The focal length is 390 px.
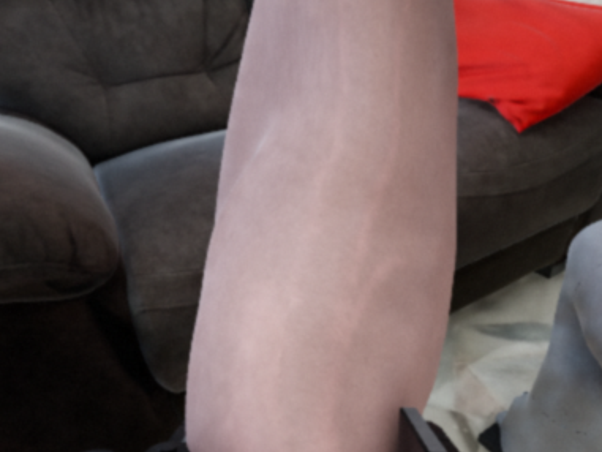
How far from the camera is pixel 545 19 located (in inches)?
33.88

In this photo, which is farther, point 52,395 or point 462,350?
point 462,350

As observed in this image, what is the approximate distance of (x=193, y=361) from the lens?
0.106 m

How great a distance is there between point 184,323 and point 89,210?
0.160 metres

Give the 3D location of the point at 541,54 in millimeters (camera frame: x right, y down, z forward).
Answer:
(429, -282, 788)

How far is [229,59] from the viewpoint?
0.976 m

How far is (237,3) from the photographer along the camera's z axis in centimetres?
100.2

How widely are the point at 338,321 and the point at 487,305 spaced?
0.989 meters

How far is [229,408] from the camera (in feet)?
0.299

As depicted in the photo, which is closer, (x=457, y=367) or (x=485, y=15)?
(x=457, y=367)

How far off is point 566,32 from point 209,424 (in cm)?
96.2

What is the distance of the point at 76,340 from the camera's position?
1.369 ft

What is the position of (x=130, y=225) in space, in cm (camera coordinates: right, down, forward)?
(-22.2, 1.1, 50.1)

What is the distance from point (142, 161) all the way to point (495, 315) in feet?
2.814

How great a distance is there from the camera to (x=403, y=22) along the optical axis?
0.648 ft

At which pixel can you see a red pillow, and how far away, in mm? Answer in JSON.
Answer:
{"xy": [522, 54], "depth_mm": 807}

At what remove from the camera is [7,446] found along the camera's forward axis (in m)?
0.411
